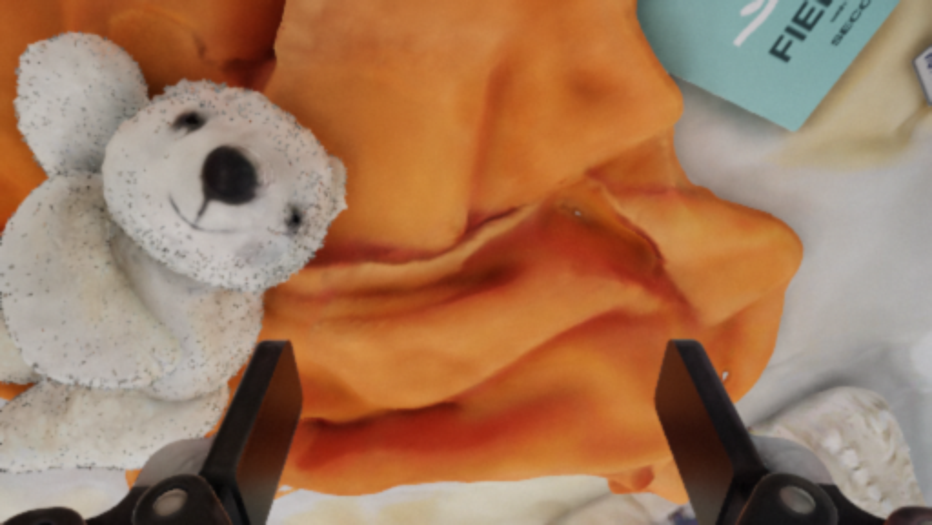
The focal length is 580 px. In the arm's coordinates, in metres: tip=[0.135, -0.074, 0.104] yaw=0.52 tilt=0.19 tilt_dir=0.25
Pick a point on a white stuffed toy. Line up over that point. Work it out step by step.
White stuffed toy: pixel (131, 175)
Spot straight below the gripper: (428, 168)
Gap right in the image ≈ -0.089 m
Gap up in the image ≈ 0.026 m
Image right, in the arm's axes = (cos(yaw), sin(yaw)) = (cos(0.52), sin(0.52)) = (0.868, 0.497)
Image up, in the arm's axes = (-sin(yaw), cos(yaw)) = (-0.497, 0.868)
Move = gap right × image right + gap up × image up = -0.089 × (0.868, 0.497) + 0.026 × (-0.497, 0.868) = (-0.090, -0.022) m
Target = tip + move = (0.135, -0.074) + (-0.090, -0.022) = (0.045, -0.096) m
Length of the move = √((-0.090)² + (-0.022)²) = 0.093 m
Already lined up (within 0.02 m)? 0.093 ≥ 0.02, so no
